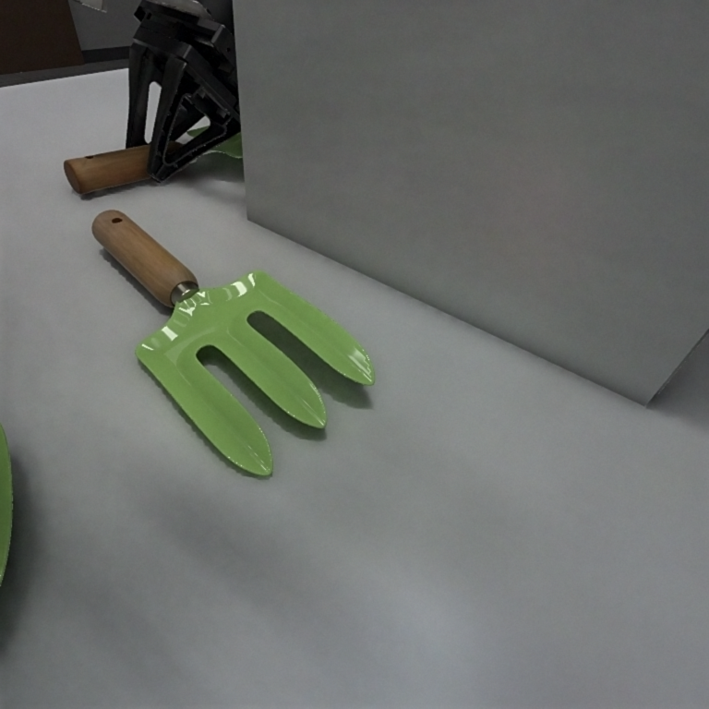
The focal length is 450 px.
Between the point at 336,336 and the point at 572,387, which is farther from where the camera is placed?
the point at 572,387

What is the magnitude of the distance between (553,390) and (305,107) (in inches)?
7.42

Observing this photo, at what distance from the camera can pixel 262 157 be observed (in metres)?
0.268

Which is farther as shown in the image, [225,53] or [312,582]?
[225,53]

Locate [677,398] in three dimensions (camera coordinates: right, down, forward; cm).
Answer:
(15.6, 2.1, 21.9)

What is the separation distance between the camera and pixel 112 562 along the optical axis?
140 millimetres

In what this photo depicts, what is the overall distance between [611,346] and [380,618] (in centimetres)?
15.4

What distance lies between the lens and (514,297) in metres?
0.221

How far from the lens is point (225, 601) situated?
13.5cm

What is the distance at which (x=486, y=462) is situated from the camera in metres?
0.181

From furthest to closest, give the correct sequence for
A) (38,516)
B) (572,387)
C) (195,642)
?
(572,387) > (38,516) > (195,642)

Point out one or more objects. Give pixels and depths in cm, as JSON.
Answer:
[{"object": "green hand fork", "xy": [174, 358], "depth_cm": 19.9}]

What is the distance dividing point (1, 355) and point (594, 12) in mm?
264

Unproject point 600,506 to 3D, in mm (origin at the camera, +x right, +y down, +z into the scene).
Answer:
(93, 57, 171)

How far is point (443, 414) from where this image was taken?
19.7cm

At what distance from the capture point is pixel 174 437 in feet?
0.575

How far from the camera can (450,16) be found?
17.5cm

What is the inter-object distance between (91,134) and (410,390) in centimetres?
37.4
